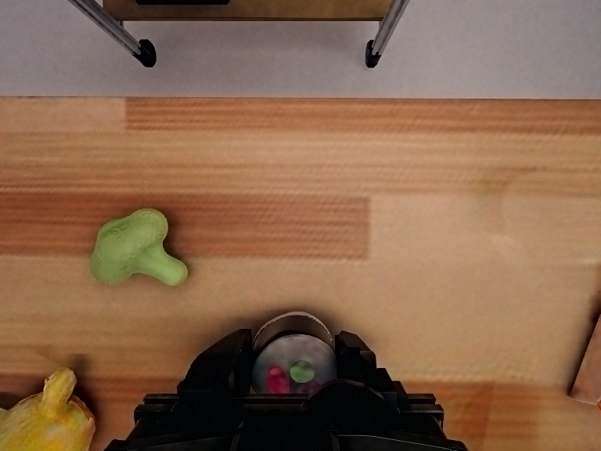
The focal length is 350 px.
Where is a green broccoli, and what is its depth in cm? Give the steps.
Pixel: (135, 249)
Edges: (138, 272), (139, 210)
Size in the image = sqrt((139 - 138)**2 + (272 - 210)**2) = 62 px
Actual size ~ 2.8 cm
Depth = focal length * actual size / size in the image = 350 * 2.8 / 62 = 15.8 cm
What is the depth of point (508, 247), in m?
0.17
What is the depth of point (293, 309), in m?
0.17
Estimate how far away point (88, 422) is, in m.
0.16
